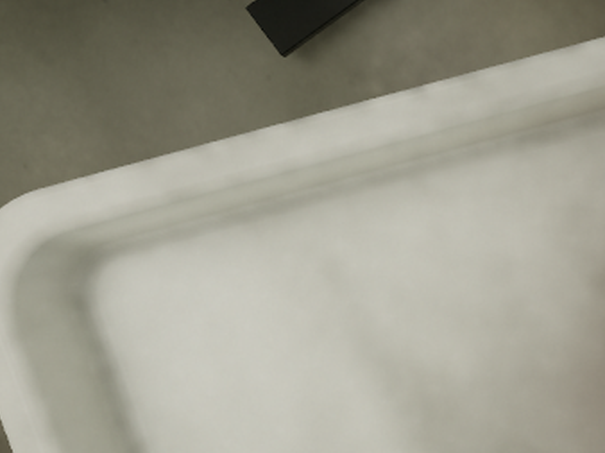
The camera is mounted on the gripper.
From the viewpoint of this photo, the surface at (455, 17) is 895 mm away.
The distance of the surface at (346, 68) from the surface at (138, 260) is about 746 mm.
The surface at (138, 260) sits 220 mm from the camera.
The scene depth at the surface at (346, 68) is 927 mm.
